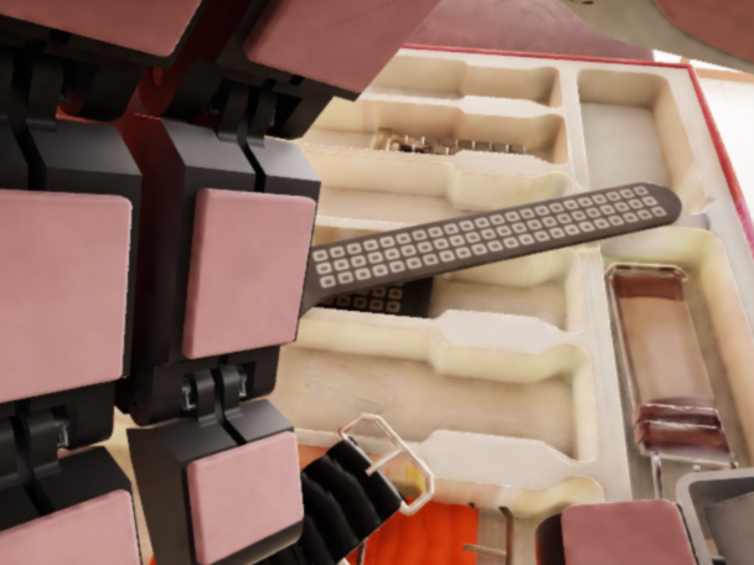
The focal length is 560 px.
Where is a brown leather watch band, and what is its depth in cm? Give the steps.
Pixel: (674, 367)
Endpoints: (627, 383), (704, 363)
Span in the image = sqrt((704 - 627)^2 + (383 - 363)^2) = 80 px
Real span ≈ 2.8 cm
Depth = focal length * real span / span in the image = 560 * 2.8 / 80 = 19.6 cm
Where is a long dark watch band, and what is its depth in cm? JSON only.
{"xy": [537, 222], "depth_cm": 20.7}
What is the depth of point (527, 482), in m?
0.149
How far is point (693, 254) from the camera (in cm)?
21.8
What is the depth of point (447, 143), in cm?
26.4
